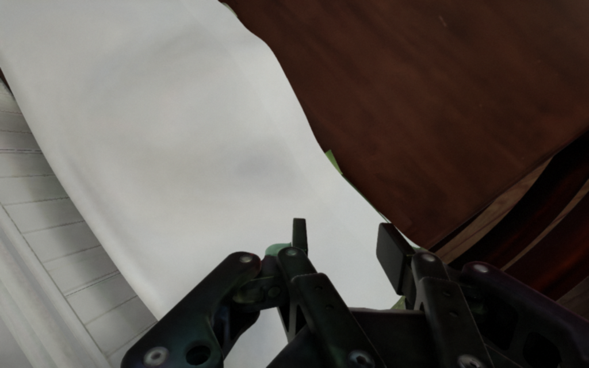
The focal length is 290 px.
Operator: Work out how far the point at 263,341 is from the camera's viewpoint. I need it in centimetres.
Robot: From the viewpoint of this photo, the point at 263,341 is 24.7cm away.
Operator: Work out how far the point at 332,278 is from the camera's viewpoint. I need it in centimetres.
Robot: From the viewpoint of this photo, the point at 332,278 is 28.5cm away.
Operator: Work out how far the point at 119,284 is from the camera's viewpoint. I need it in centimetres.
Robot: From the viewpoint of this photo, the point at 119,284 is 44.0cm away.
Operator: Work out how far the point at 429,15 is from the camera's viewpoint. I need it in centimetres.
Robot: From the viewpoint of this photo, the point at 429,15 is 33.1cm away.
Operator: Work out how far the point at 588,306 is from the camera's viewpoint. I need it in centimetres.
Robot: From the viewpoint of this photo, the point at 588,306 is 93.6cm away.
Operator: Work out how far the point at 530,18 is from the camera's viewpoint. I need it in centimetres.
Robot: From the viewpoint of this photo, the point at 530,18 is 30.5cm away.
